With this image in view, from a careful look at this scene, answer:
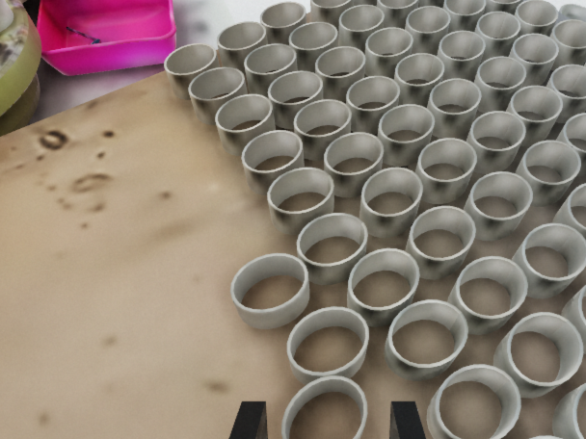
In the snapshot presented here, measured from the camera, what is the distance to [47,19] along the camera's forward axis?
0.392 m

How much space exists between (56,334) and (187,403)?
70mm

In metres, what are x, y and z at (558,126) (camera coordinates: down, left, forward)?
(-0.056, -0.162, 0.261)

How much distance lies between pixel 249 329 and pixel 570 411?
0.437 feet

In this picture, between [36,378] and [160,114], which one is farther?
[160,114]

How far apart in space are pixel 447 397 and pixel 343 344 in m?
0.049

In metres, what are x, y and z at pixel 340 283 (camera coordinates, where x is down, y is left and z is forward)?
(0.031, -0.023, 0.207)

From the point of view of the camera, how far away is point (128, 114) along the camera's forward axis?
290mm

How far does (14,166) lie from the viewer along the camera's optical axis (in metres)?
0.269

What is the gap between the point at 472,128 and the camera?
0.238 m

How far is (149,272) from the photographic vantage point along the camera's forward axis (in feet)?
0.719

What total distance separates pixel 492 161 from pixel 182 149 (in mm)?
174

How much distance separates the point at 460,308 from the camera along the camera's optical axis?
179 mm

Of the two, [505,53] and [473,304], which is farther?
[505,53]

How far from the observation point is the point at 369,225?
0.218 meters

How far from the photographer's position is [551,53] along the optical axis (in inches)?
11.13

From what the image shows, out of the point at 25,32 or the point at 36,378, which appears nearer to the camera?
the point at 36,378
